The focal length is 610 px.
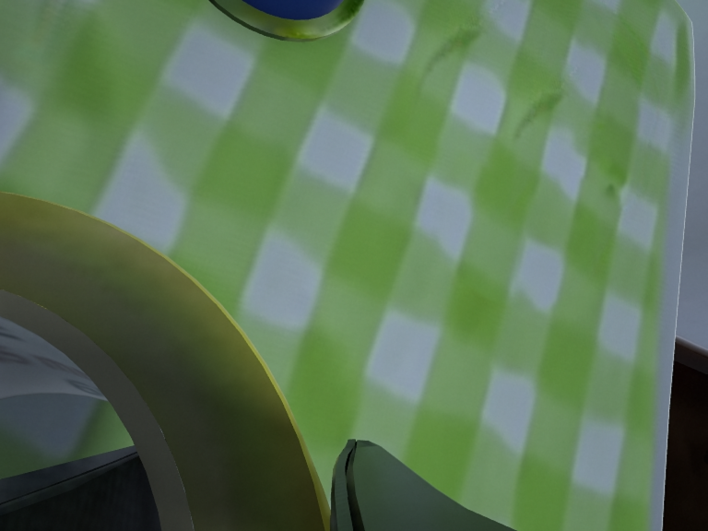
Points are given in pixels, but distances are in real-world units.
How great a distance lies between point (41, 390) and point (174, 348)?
0.05m

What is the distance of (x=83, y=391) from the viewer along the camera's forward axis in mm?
106

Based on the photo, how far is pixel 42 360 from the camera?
0.296ft

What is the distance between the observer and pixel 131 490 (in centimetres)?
6.1

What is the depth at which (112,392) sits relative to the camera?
0.07m

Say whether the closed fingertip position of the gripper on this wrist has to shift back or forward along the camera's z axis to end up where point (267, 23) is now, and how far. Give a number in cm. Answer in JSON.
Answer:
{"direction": "forward", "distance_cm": 16.5}

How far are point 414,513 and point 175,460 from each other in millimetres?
32

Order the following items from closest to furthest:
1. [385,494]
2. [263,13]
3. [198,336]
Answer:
[385,494], [198,336], [263,13]

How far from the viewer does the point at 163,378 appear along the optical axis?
6.7 centimetres

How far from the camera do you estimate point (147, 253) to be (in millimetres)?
74

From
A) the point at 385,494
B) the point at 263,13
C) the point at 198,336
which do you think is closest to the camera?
the point at 385,494

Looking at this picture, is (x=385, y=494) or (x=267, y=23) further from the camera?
(x=267, y=23)

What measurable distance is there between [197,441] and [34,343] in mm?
31

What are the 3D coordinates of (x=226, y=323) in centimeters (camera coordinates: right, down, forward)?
(-1.5, 0.7, 7.0)

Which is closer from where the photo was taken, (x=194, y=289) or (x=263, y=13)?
(x=194, y=289)

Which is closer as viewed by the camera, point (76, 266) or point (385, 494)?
point (385, 494)

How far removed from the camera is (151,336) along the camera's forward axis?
0.228ft

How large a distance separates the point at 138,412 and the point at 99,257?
0.80 inches

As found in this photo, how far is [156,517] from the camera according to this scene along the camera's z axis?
0.07 metres

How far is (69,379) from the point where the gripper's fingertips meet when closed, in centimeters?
4.1

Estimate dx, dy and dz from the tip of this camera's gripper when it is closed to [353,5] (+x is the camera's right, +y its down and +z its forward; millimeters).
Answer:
(12, -141, 188)

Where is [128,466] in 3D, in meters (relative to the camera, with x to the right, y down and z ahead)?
(-0.022, 0.020, 0.060)

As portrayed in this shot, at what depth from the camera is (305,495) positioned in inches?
2.43

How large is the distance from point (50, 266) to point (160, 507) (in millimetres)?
32

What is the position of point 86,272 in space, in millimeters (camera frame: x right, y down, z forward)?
(-32, 1, 73)
